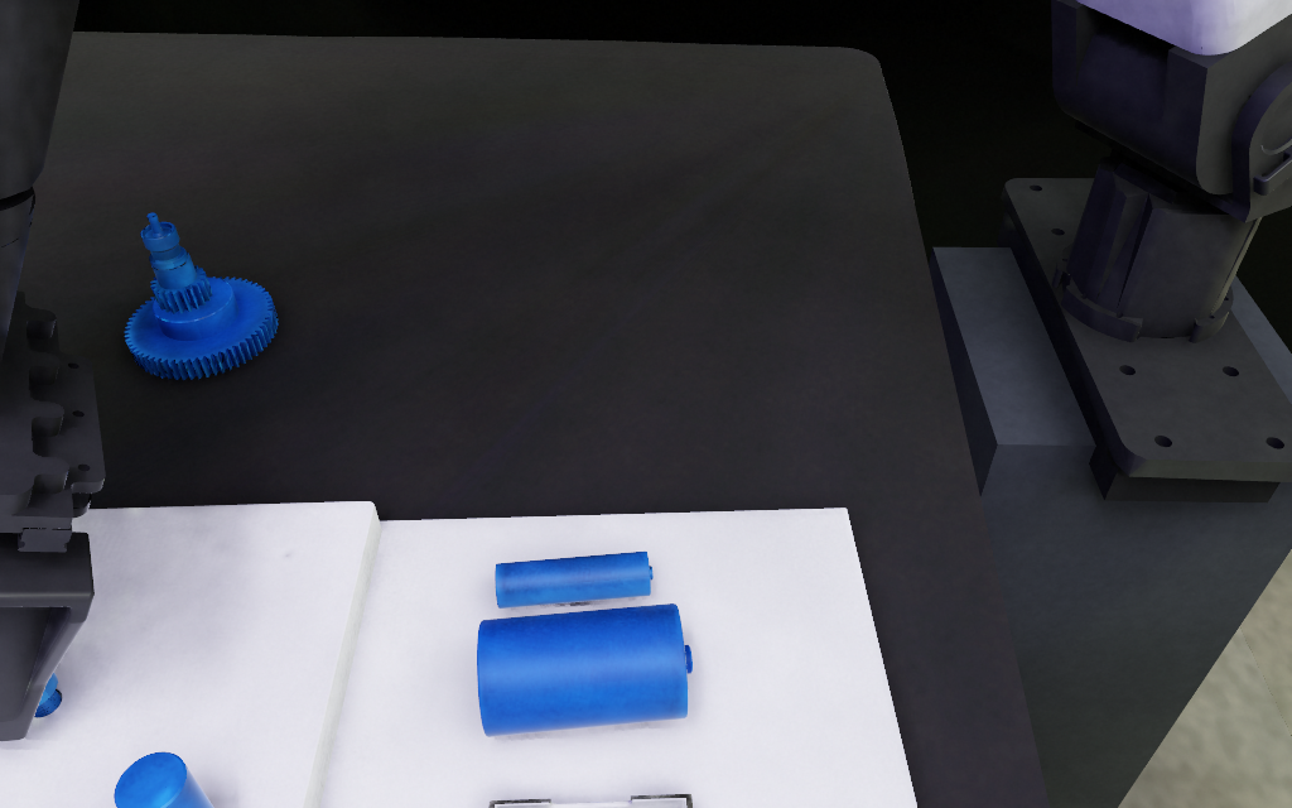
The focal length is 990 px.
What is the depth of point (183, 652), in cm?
29.8
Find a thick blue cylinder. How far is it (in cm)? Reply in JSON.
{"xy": [567, 657], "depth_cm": 27.4}
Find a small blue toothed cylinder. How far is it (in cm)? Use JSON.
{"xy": [183, 288], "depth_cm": 41.9}
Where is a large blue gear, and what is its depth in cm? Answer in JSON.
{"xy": [158, 332], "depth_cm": 43.0}
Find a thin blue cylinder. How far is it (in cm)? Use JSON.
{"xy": [548, 573], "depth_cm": 31.7}
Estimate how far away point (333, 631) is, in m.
0.303
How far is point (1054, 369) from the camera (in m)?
0.424
